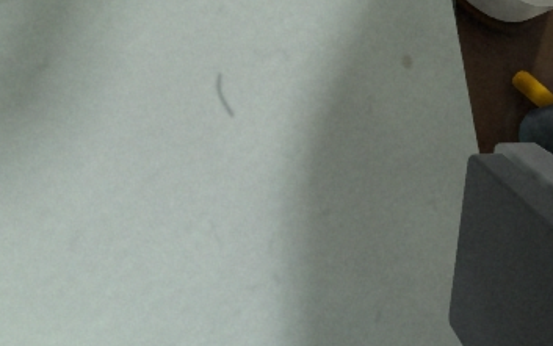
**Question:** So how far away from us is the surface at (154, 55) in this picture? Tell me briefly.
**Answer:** The depth of the surface at (154, 55) is 16.5cm.

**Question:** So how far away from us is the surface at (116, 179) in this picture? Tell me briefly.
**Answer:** The depth of the surface at (116, 179) is 15.7cm.

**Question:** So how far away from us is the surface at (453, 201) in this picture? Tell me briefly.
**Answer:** The depth of the surface at (453, 201) is 21.1cm.

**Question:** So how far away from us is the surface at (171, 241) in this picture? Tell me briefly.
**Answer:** The depth of the surface at (171, 241) is 16.3cm.

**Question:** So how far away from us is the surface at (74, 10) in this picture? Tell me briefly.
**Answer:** The depth of the surface at (74, 10) is 15.5cm.

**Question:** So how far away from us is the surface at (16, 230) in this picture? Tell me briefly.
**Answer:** The depth of the surface at (16, 230) is 14.4cm.

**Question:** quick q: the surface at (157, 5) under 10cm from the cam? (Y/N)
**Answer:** N.

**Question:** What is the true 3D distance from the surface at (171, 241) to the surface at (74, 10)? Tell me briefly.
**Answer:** The surface at (74, 10) lies at a distance from the surface at (171, 241) of about 4.7cm.

